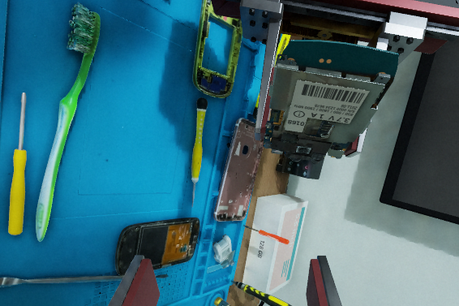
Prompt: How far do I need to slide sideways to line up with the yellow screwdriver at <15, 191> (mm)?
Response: 164mm to the left

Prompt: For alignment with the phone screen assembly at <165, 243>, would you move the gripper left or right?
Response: Left

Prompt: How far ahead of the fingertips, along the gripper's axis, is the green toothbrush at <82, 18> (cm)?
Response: 16.1cm

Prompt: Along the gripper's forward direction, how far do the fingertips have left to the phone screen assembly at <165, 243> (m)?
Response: 0.170m

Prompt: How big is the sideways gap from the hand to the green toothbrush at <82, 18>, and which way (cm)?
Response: 11.5cm to the left

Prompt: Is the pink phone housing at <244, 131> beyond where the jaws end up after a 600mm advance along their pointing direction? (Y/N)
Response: N

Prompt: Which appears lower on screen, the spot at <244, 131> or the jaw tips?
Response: The jaw tips

